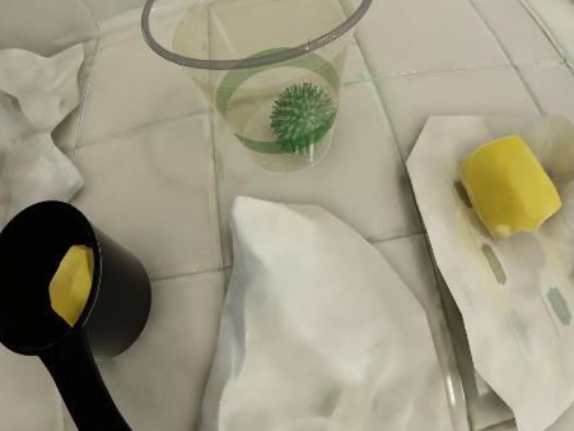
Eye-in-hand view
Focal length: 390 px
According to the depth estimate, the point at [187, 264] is 21.0 cm from the camera.
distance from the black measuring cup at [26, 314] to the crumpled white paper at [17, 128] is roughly 16.3 cm
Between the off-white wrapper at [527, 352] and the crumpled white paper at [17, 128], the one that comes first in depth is the off-white wrapper.
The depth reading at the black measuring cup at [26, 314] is 17.5 cm.
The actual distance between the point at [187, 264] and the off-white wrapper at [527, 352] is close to 18.6 cm.
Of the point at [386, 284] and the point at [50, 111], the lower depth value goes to the point at [386, 284].
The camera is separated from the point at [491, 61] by 24.2 cm.
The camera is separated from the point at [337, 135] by 23.1 cm.
